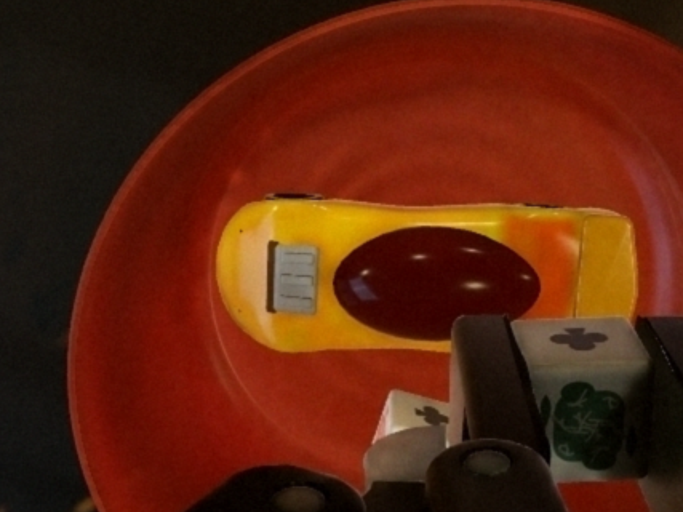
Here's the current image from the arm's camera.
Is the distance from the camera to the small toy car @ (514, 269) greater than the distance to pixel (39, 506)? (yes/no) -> No.
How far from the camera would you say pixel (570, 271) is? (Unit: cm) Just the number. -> 22.8
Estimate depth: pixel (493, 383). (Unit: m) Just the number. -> 0.149
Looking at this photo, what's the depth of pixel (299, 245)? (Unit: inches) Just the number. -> 9.0
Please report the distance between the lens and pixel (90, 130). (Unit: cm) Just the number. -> 23.6
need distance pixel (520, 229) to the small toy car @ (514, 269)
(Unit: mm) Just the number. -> 7
